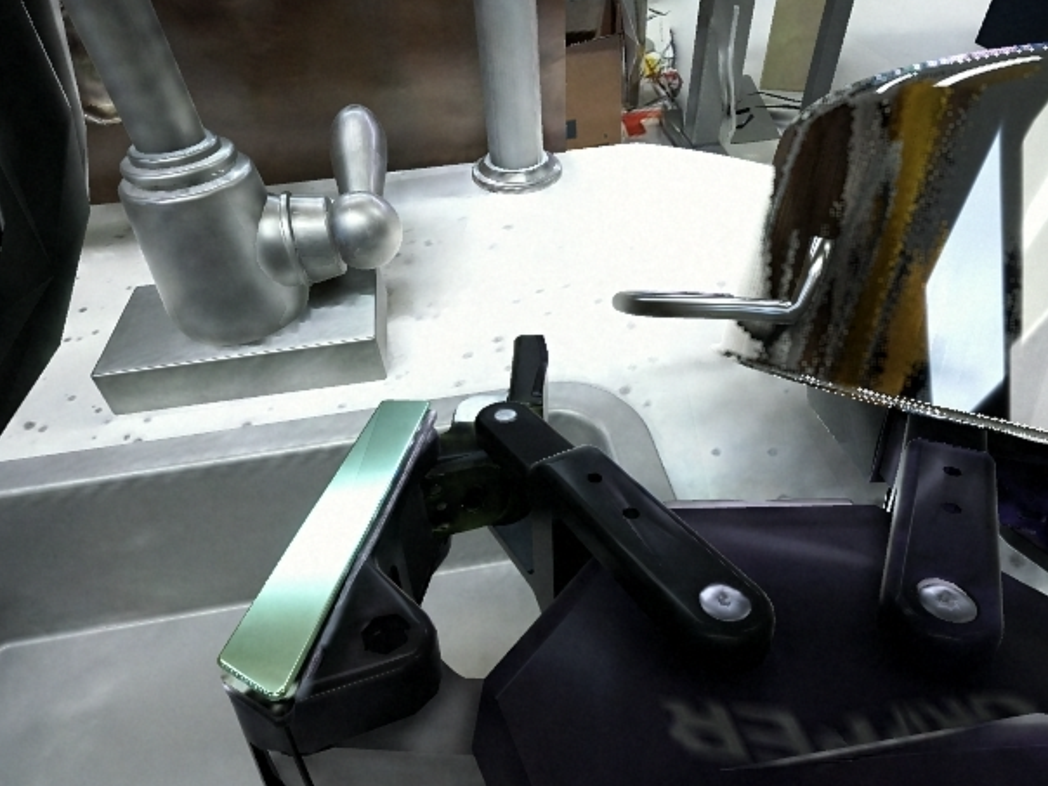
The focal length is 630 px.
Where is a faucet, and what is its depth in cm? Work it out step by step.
Location: (229, 311)
Endpoints: (211, 131), (247, 398)
Size in pixels = sqrt((247 - 211)^2 + (398 - 131)^2) = 269 px
Actual size: about 8.3 cm
Depth = focal length * actual size / size in pixels = 630 * 8.3 / 269 = 19.4 cm
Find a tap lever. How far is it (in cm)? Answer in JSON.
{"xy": [356, 146], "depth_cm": 22.0}
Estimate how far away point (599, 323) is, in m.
0.234
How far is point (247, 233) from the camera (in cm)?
18.6
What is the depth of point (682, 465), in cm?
18.4
